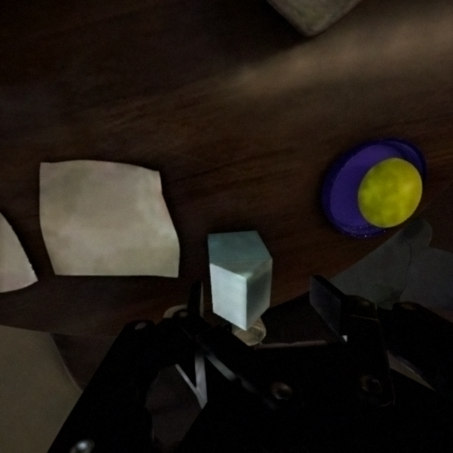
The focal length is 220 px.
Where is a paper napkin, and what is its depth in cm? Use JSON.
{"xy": [124, 235], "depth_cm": 20.8}
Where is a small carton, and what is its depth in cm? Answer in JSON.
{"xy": [248, 260], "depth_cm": 17.8}
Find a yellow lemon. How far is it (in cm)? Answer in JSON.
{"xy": [386, 191], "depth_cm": 17.7}
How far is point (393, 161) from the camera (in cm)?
18.0
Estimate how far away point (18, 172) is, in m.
0.18
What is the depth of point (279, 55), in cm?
17.0
